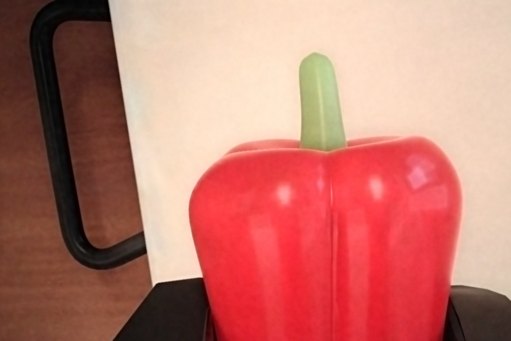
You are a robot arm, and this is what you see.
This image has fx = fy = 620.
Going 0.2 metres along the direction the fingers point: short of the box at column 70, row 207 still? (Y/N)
N

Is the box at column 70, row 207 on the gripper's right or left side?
From what I can see, left.

